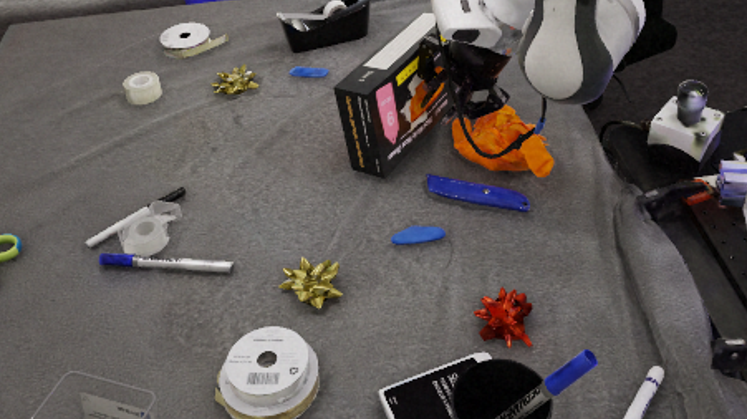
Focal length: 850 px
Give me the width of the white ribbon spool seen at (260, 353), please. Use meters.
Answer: 0.079
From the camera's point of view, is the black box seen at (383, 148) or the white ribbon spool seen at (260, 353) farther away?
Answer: black box
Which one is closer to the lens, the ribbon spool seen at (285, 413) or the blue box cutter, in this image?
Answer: ribbon spool
